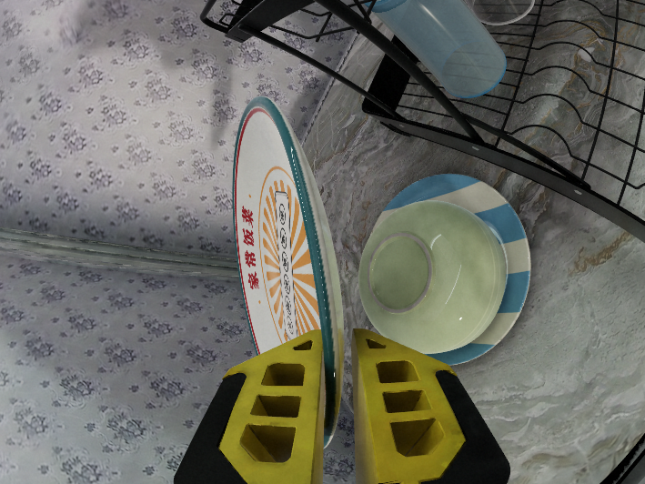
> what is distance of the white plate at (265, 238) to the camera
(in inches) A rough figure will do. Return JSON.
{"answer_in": 8}
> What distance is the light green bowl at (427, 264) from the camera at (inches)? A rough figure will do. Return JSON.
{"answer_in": 9}
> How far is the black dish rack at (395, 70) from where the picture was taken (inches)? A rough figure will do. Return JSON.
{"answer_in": 12}
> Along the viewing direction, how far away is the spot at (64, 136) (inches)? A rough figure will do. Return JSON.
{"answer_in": 13}
